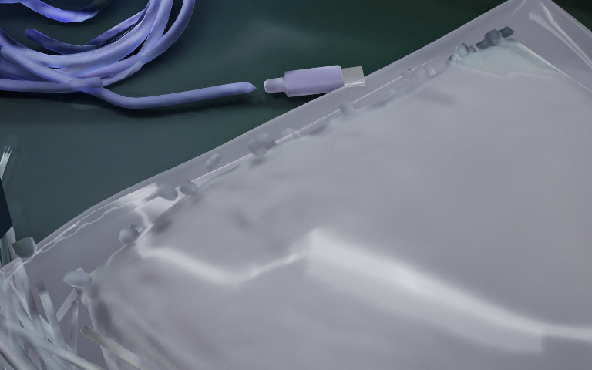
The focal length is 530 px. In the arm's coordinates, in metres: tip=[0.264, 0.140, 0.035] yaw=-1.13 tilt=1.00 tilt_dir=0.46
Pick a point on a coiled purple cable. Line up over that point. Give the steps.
Coiled purple cable: at (14, 74)
Where the gripper would land: (301, 280)
Gap right in the picture ≈ -0.098 m
Gap up in the picture ≈ 0.077 m
Picture right, in the arm's axes = (cos(yaw), sin(yaw)) = (cos(-1.13), sin(-1.13)) = (0.427, -0.904)
Picture up, in the arm's axes = (-sin(yaw), cos(yaw)) = (0.904, 0.427)
Move = gap right × picture right + gap up × picture up = -0.098 × (0.427, -0.904) + 0.077 × (0.904, 0.427) = (0.028, 0.121) m
Target = tip + move = (0.264, 0.140) + (0.028, 0.121) = (0.292, 0.261) m
Distance to move = √(0.028² + 0.121²) = 0.124 m
Lined up to begin with (within 0.02 m)? 0.124 ≥ 0.02, so no
